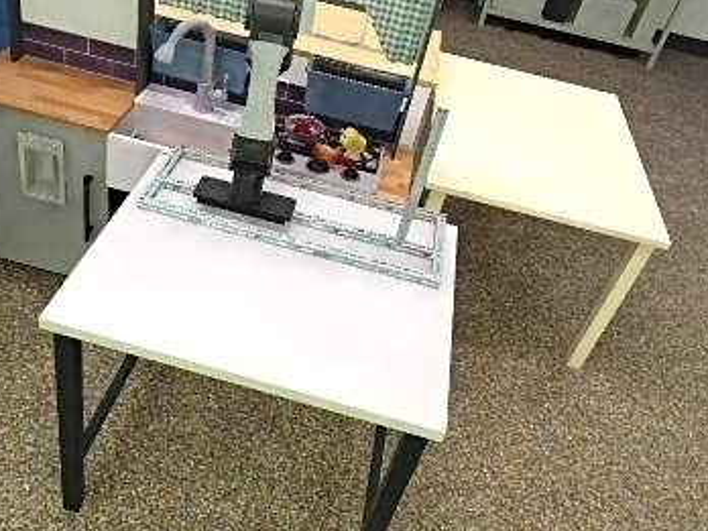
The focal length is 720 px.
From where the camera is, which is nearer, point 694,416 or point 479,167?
point 479,167

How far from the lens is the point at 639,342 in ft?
7.650

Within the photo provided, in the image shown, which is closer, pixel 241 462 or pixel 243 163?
pixel 243 163

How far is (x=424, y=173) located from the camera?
133.1 centimetres

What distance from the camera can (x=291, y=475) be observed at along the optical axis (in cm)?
165.9

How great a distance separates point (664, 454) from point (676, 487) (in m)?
0.099

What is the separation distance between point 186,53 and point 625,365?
5.079 feet

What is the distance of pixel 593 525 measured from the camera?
175.5cm

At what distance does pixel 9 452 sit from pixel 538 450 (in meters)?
1.277

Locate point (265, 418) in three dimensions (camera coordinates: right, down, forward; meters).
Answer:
(-0.221, 0.374, 1.765)

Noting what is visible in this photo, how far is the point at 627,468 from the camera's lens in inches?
75.51

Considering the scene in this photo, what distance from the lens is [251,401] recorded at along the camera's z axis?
5.880ft

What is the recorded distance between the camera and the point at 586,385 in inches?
83.65

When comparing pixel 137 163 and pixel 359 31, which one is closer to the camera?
pixel 137 163

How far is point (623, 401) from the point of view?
210.8 cm

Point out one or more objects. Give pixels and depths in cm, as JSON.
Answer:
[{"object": "blue bin", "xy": [375, 108], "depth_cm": 176.7}, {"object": "faucet", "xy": [175, 37], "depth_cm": 160.7}]

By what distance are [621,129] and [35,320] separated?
1.831m

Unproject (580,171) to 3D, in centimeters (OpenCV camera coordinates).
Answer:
(61.9, -26.0, 204.6)
